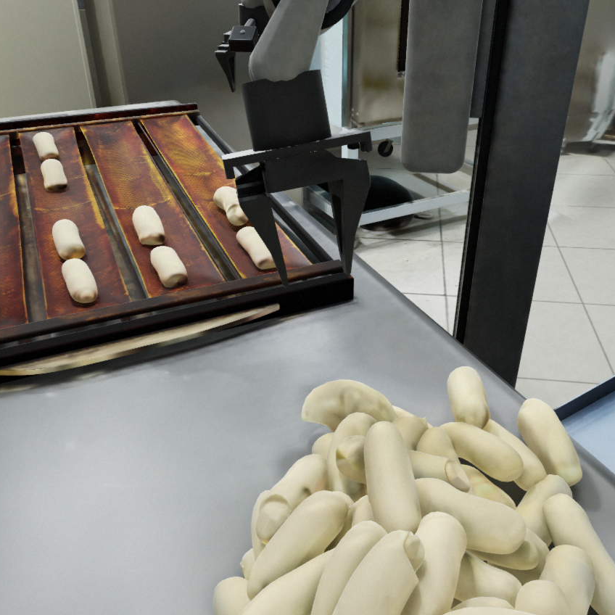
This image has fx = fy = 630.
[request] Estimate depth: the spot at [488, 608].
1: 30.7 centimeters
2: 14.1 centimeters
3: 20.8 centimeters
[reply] 1
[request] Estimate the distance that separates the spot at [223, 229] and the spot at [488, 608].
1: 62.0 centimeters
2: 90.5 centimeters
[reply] 1
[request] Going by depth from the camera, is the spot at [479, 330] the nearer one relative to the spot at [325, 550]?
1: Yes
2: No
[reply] 2
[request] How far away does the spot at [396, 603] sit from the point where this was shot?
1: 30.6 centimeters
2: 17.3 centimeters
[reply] 1
